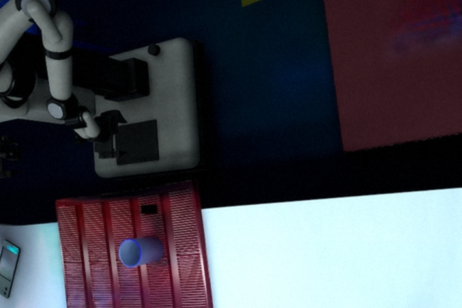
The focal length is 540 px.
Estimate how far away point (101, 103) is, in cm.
211.0
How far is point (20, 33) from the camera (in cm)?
121.4
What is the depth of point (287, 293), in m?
1.124
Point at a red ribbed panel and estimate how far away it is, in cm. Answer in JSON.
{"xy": [94, 231], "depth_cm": 138.3}
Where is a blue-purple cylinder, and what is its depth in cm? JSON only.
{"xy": [132, 255], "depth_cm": 125.8}
